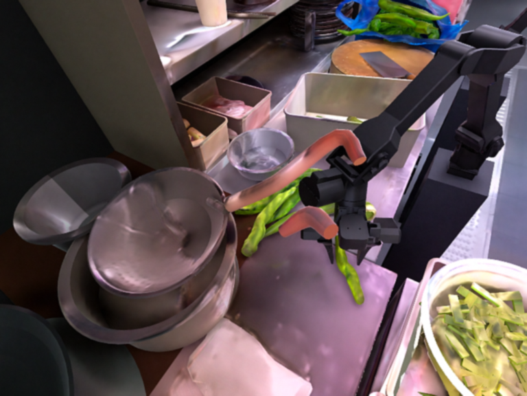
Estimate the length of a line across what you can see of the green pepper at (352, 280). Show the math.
True size ≈ 12.6 cm
Edges: (335, 246), (363, 302)
Apparent size = sqrt((363 - 335)^2 + (302 - 246)^2) = 63 px
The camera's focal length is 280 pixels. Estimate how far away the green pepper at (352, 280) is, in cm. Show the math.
Depth = focal length * true size / apparent size = 280 * 12.6 / 63 = 56.0 cm
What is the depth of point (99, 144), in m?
0.90
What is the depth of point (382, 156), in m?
0.45
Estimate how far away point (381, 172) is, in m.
0.78
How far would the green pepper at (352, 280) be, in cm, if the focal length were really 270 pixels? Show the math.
Depth = focal length * true size / apparent size = 270 * 12.6 / 63 = 54.0 cm
